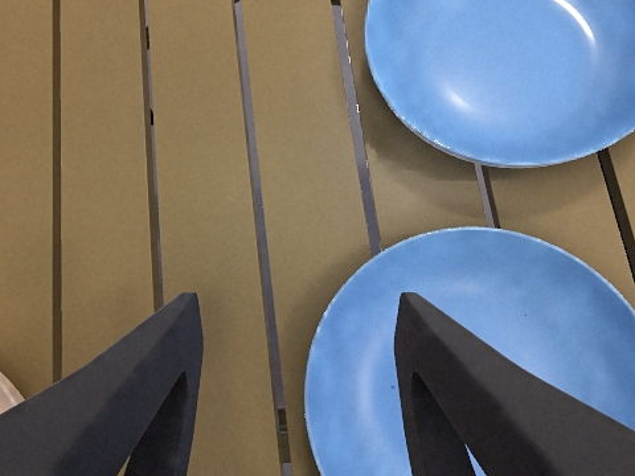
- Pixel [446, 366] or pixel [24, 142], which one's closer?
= pixel [446, 366]
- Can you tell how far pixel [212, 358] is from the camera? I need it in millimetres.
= 234
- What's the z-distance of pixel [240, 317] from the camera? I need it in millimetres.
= 237
